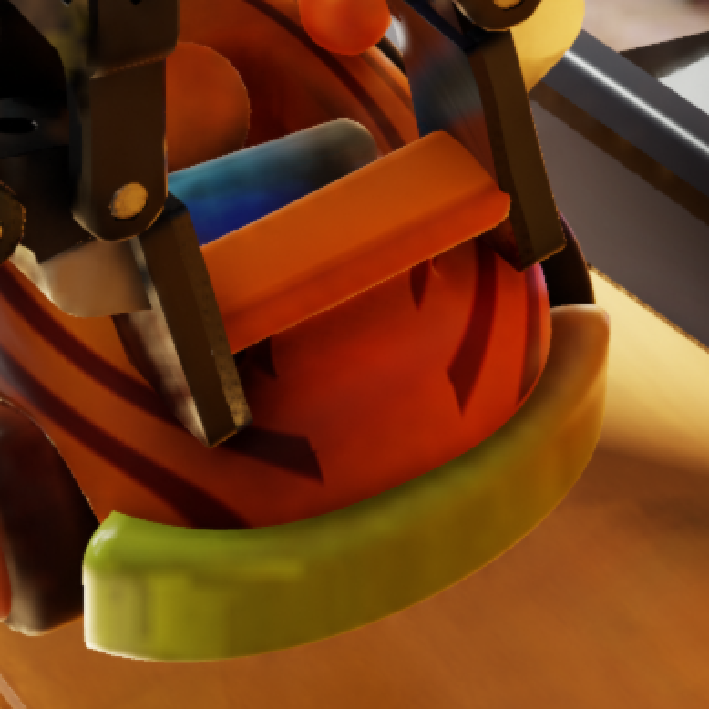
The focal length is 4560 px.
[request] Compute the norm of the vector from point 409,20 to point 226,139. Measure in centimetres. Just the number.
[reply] 4.7
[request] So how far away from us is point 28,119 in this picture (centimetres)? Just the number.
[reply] 55.4
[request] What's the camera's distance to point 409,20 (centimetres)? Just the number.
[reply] 58.1
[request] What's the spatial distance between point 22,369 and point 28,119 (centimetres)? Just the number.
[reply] 5.6
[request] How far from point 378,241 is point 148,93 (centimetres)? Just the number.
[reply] 4.9
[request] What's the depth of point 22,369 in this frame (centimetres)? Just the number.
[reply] 60.0
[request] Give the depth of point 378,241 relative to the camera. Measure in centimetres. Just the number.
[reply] 57.9
